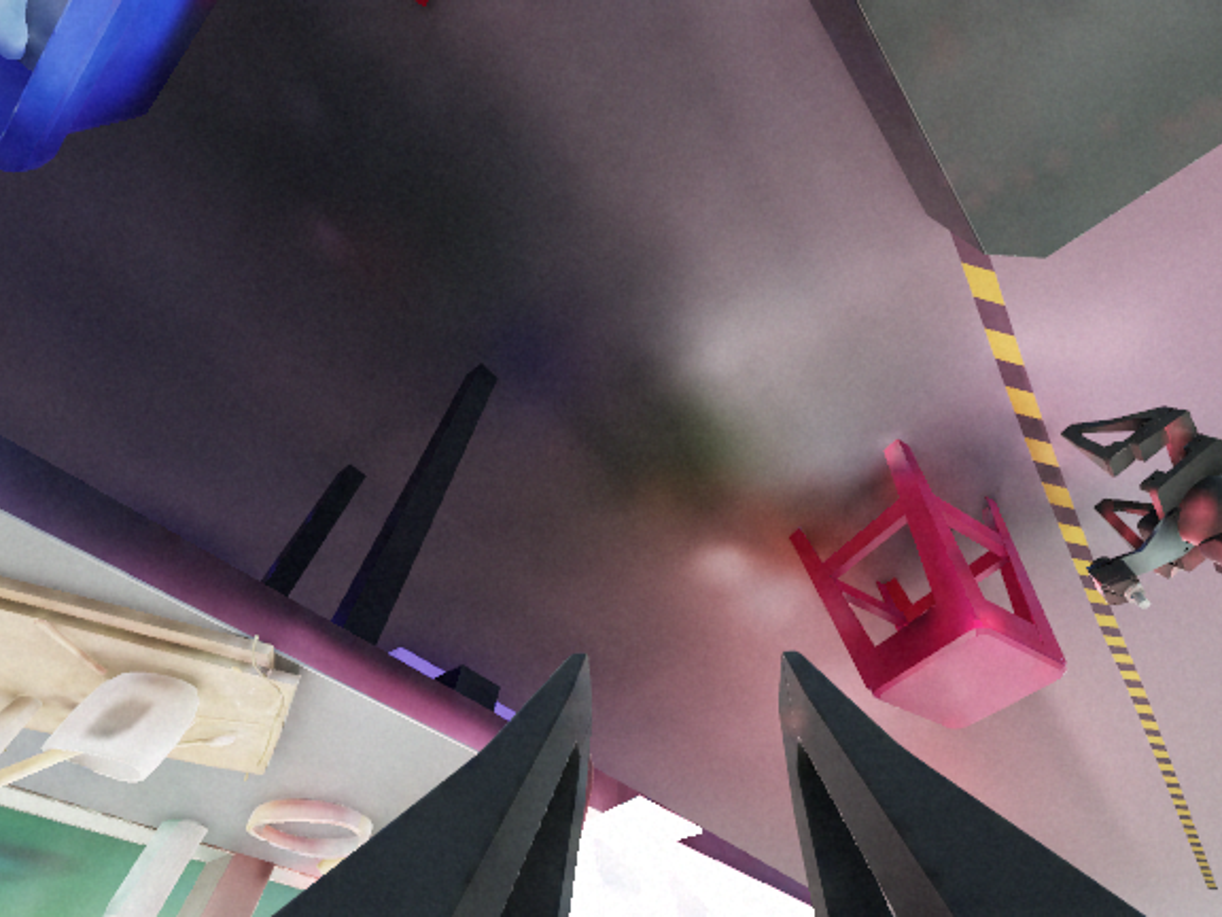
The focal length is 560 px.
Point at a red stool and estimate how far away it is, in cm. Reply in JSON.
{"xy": [938, 671], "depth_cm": 102.7}
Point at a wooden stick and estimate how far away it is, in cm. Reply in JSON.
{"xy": [11, 771], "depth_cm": 24.5}
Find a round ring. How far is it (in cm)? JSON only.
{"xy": [293, 814], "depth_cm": 40.1}
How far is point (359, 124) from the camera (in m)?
0.88
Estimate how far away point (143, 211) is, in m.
0.96
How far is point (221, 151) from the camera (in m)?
0.90
